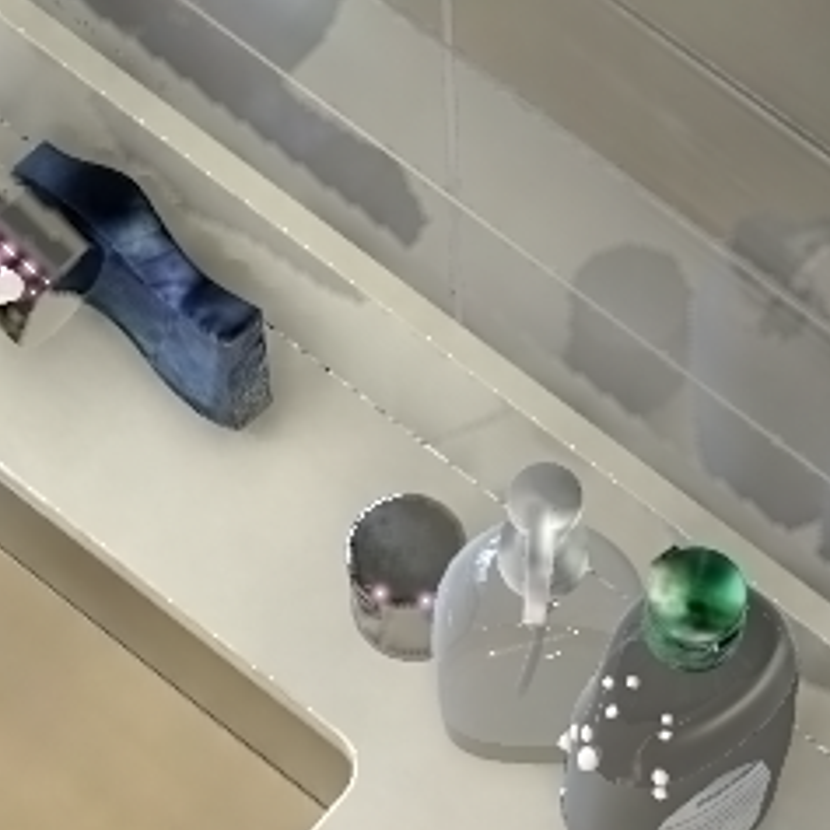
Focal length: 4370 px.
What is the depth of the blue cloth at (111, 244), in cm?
156.6
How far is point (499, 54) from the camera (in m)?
1.273
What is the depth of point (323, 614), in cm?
157.2
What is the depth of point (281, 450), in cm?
159.3
